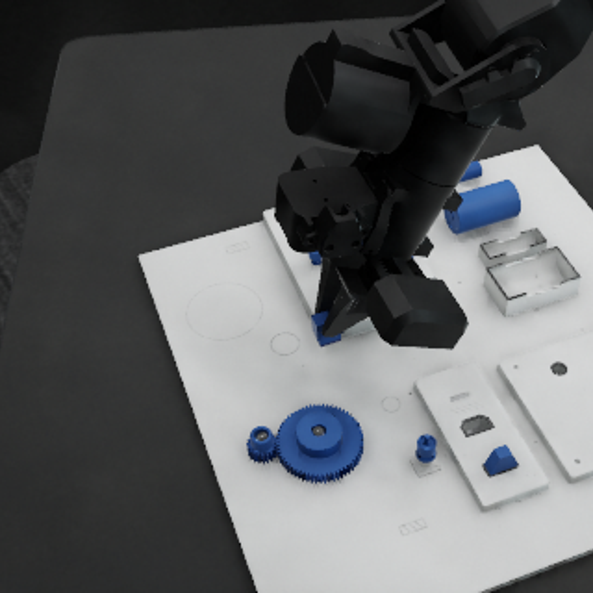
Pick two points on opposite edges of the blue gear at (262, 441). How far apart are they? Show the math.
Physical size ≈ 2.5 cm
Edges: (262, 426), (262, 461)
Size in pixels = 461 - 426 = 35 px
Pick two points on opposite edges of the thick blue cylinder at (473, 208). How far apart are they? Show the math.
Physical size ≈ 6.5 cm
Edges: (445, 217), (518, 195)
Size in pixels = √((518 - 445)² + (217 - 195)²) = 76 px
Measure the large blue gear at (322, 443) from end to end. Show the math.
Physical size ≈ 6.2 cm
Edges: (276, 443), (363, 443)
Size in pixels = 363 - 276 = 87 px
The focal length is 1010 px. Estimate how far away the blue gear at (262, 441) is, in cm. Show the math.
Distance from the camera = focal length × physical size / size in pixels = 1010 × 2.5 / 35 = 72.1 cm
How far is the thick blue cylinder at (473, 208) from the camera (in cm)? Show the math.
Distance from the camera = focal length × physical size / size in pixels = 1010 × 6.5 / 76 = 86.4 cm
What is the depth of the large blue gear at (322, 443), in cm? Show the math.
Distance from the camera = focal length × physical size / size in pixels = 1010 × 6.2 / 87 = 72.0 cm
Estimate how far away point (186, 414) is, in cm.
75.8
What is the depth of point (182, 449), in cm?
73.7
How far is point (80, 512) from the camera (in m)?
0.704
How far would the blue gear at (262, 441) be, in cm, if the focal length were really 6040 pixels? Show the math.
Distance from the camera = focal length × physical size / size in pixels = 6040 × 2.5 / 35 = 431.4 cm
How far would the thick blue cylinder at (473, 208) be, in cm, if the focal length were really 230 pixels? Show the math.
Distance from the camera = focal length × physical size / size in pixels = 230 × 6.5 / 76 = 19.7 cm
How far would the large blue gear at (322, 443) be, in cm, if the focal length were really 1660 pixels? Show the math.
Distance from the camera = focal length × physical size / size in pixels = 1660 × 6.2 / 87 = 118.3 cm
